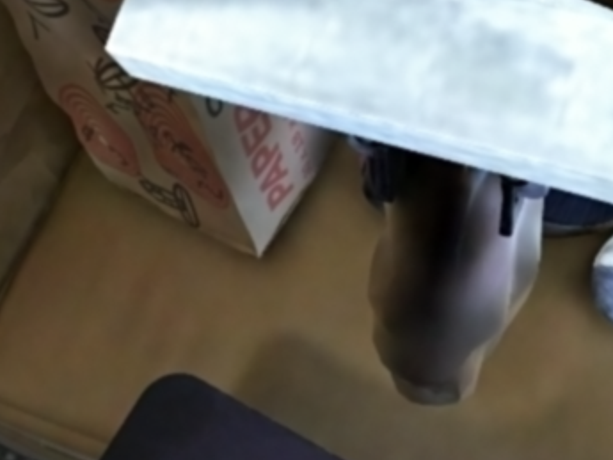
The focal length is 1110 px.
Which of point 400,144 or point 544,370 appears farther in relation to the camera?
point 544,370

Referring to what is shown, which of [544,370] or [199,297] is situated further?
[199,297]

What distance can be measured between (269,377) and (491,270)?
0.42 m

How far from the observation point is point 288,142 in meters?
0.84

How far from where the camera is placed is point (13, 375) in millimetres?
905

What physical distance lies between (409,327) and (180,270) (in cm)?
42.7

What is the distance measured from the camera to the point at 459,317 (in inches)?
18.05

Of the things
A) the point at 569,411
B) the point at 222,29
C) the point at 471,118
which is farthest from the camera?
the point at 569,411

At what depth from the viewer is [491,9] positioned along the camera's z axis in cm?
25.4

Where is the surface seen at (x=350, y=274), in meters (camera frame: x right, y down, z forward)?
(0.034, 0.034, 0.863)

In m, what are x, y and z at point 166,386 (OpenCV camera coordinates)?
(-0.072, 0.080, 0.574)

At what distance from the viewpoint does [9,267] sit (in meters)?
0.94

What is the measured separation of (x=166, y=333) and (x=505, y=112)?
0.66m

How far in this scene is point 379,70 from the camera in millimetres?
258

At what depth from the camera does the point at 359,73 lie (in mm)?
260

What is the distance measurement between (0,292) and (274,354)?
0.25 metres

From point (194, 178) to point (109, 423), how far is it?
0.21 m

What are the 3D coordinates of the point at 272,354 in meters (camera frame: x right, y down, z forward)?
(-0.026, 0.095, 0.852)

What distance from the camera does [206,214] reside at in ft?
2.83

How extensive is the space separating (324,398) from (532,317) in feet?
0.55

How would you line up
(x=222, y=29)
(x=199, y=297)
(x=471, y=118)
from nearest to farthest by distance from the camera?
(x=471, y=118) < (x=222, y=29) < (x=199, y=297)

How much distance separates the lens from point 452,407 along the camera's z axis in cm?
81.7

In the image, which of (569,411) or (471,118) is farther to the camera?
(569,411)
